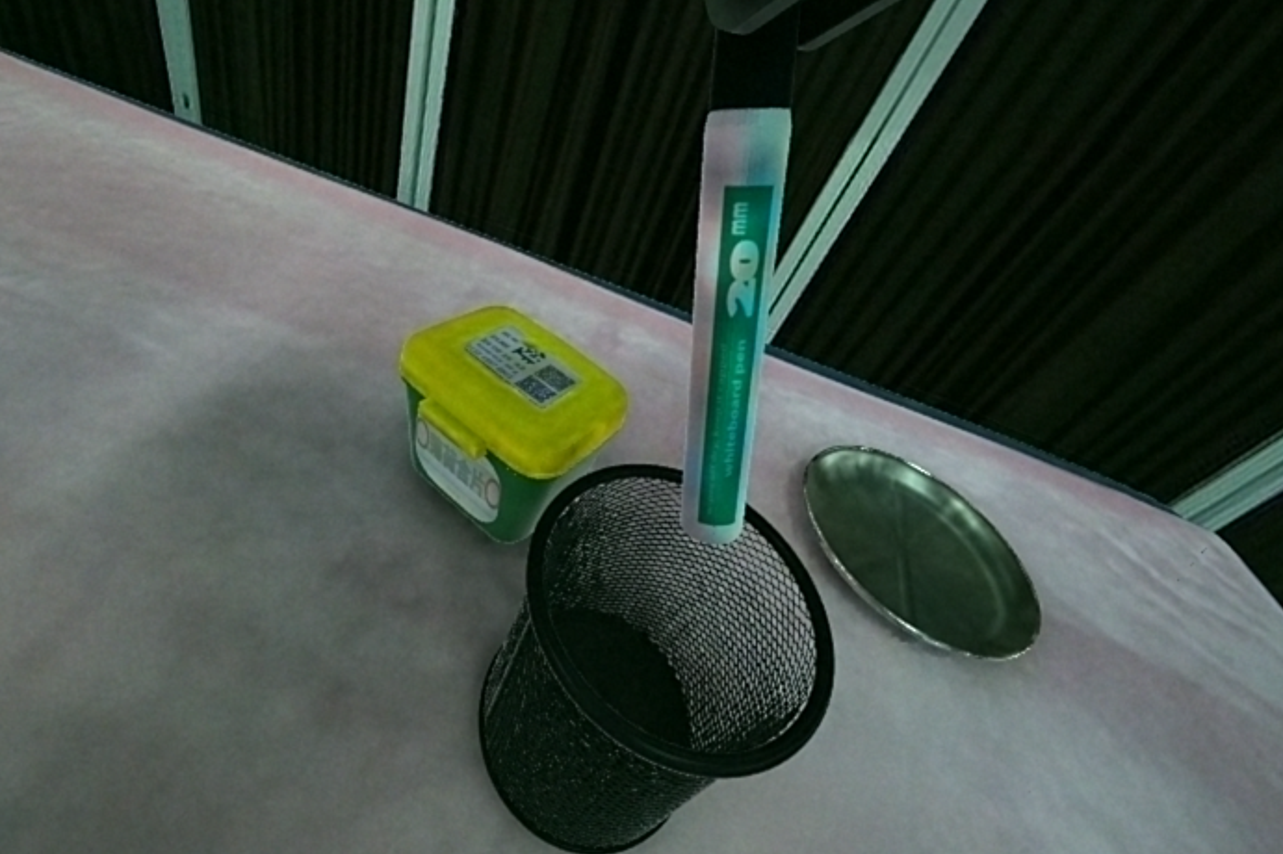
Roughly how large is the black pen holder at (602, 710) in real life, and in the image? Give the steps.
Real size ≈ 12.4 cm
Opposite edges: (479, 734), (798, 555)
Apparent size = √((798 − 479)² + (734 − 555)²) = 366 px
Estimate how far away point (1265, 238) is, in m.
0.484
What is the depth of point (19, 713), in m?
0.169
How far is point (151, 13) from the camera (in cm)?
84.9
